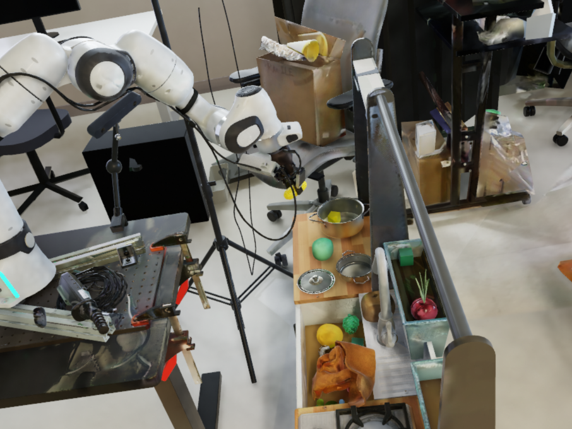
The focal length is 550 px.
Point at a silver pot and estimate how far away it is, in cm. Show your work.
Pixel: (355, 219)
Opposite edges: (317, 209), (363, 225)
Size in the image = sqrt((363 - 317)**2 + (225 - 209)**2) = 49 px
True size ~ 14.1 cm
Depth = focal length * true size / size in the image = 550 * 14.1 / 49 = 158.3 cm
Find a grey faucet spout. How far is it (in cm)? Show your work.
Pixel: (385, 311)
Opposite edges: (376, 248), (390, 317)
Size in the image = sqrt((390 - 376)**2 + (317 - 248)**2) = 70 px
True size ~ 15.6 cm
Depth = focal length * true size / size in the image = 550 * 15.6 / 70 = 122.6 cm
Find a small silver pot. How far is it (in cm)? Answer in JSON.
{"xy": [351, 264], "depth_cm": 148.0}
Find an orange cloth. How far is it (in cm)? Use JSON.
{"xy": [359, 360], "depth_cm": 114.8}
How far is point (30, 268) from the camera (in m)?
1.235
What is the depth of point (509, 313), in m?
2.030
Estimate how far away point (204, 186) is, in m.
1.832
